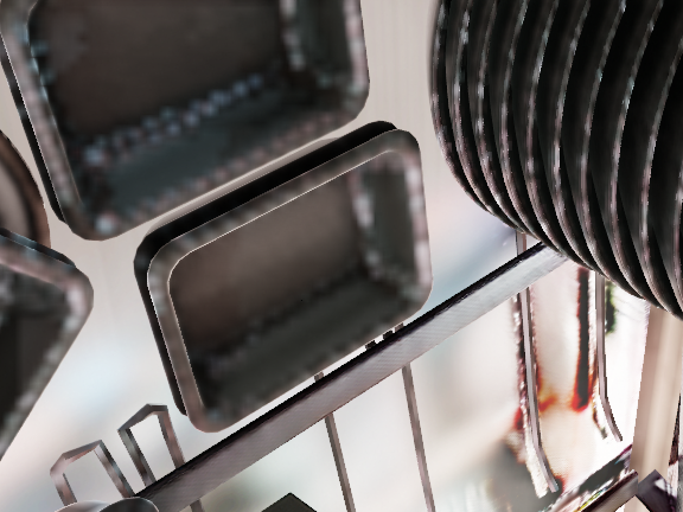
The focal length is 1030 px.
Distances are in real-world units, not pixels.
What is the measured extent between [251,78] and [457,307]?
111 mm

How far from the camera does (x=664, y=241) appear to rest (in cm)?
23.3

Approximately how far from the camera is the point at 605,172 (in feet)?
0.78

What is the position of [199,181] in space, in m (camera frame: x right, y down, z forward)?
(-0.036, -0.019, 0.261)

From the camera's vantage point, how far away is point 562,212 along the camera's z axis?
0.852 feet

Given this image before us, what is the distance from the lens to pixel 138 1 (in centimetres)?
25.3

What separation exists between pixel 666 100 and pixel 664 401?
12.18 inches

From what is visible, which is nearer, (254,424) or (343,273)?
(254,424)

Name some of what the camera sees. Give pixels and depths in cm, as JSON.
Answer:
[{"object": "metal dish rack", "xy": [280, 427], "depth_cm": 31.7}]

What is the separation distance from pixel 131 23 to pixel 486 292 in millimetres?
158

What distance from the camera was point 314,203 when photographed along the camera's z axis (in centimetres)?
31.7

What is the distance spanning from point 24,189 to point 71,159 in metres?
0.01

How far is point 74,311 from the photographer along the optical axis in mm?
242

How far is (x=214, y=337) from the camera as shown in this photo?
1.033 ft

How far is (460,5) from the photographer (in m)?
0.26

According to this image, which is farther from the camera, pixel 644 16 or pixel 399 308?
pixel 399 308

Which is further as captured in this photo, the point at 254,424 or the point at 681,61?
the point at 254,424

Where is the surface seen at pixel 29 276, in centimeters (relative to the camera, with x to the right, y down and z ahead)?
(-7.4, 0.5, 24.2)
